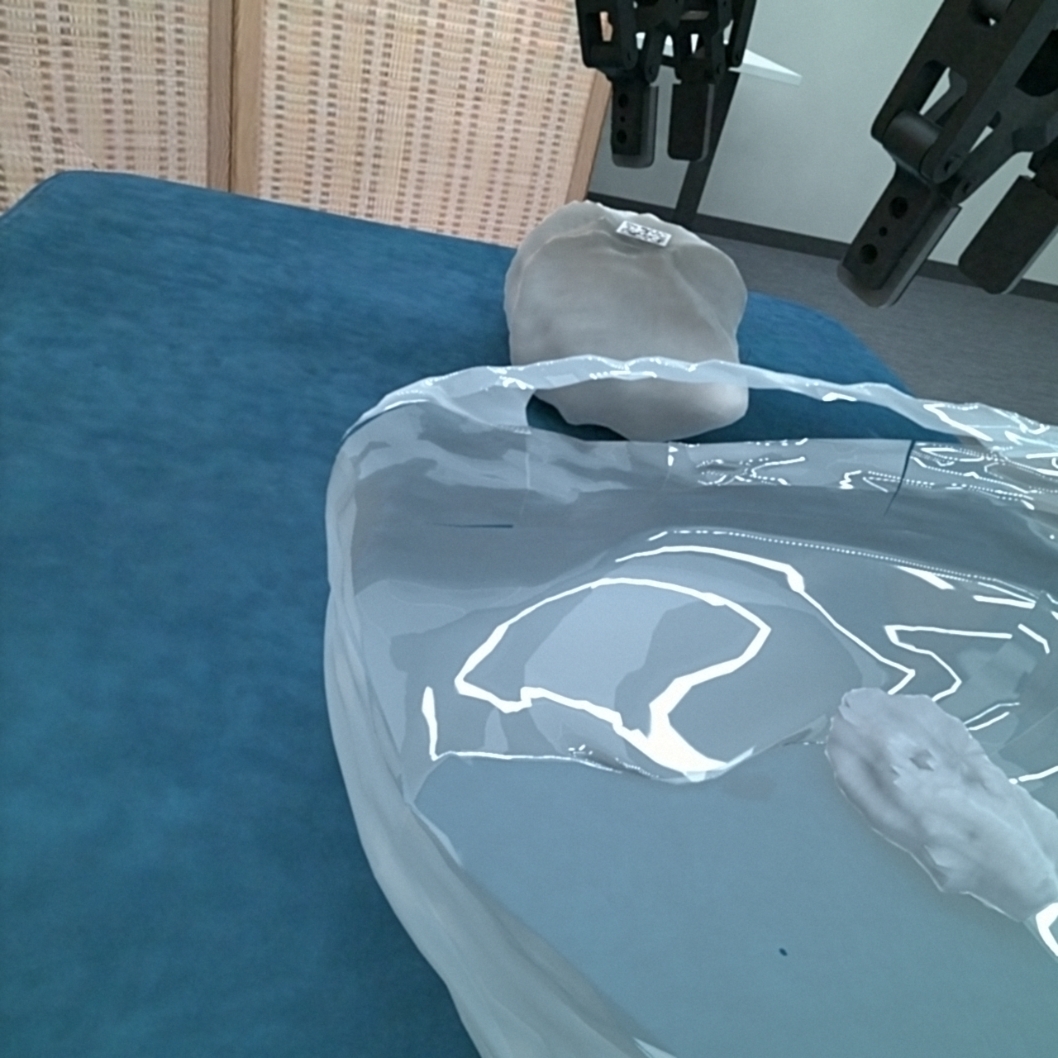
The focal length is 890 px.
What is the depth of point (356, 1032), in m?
0.23
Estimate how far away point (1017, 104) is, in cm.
24.8
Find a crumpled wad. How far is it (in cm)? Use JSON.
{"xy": [888, 780], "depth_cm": 31.0}
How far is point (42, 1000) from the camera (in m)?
0.22
